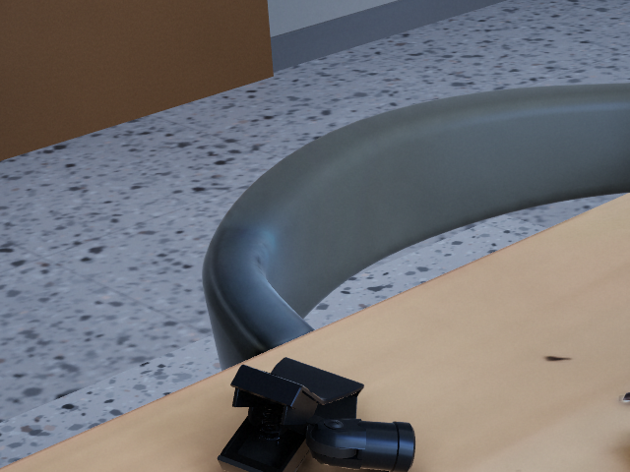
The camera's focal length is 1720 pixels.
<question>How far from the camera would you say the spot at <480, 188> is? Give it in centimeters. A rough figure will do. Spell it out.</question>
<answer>one hundred thirty-one centimetres</answer>
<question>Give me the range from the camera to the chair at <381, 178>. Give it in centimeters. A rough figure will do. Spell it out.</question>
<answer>one hundred twenty-five centimetres</answer>
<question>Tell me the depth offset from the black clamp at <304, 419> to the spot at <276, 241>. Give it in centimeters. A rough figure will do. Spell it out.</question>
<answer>thirty-nine centimetres</answer>
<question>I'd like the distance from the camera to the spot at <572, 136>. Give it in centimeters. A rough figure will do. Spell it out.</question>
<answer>one hundred thirty-three centimetres</answer>
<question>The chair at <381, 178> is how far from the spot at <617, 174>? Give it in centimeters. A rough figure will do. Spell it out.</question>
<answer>twenty-one centimetres</answer>
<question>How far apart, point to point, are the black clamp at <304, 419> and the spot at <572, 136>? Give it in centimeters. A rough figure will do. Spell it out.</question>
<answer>sixty-five centimetres</answer>
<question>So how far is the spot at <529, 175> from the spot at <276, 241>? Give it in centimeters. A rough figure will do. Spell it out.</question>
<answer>twenty-eight centimetres</answer>
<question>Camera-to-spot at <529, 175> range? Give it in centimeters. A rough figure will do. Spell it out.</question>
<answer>one hundred thirty-two centimetres</answer>
